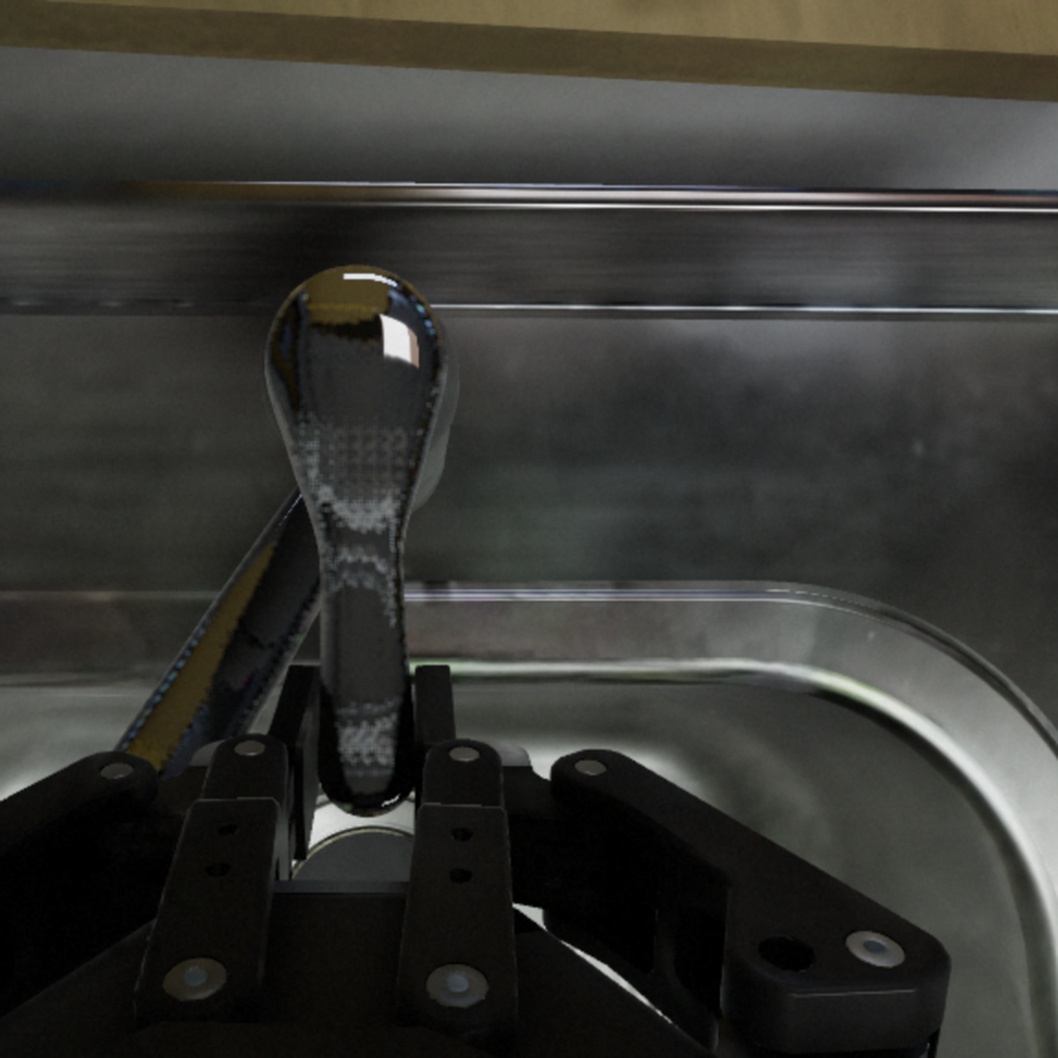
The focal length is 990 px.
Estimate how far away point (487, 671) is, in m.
0.295
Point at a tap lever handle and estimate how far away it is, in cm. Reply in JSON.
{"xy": [337, 414], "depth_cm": 19.7}
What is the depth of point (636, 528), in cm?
30.3
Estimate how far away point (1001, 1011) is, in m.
0.304
